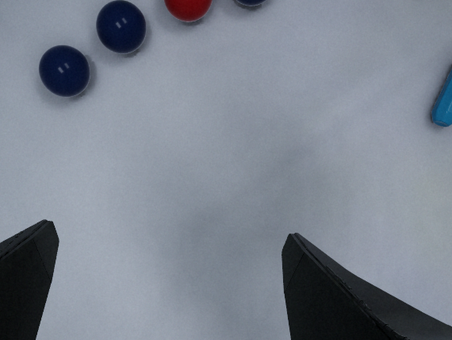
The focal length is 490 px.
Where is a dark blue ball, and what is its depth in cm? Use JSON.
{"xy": [114, 32], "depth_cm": 31.4}
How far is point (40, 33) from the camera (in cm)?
34.4
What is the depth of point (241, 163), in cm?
35.4
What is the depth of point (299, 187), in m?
0.36
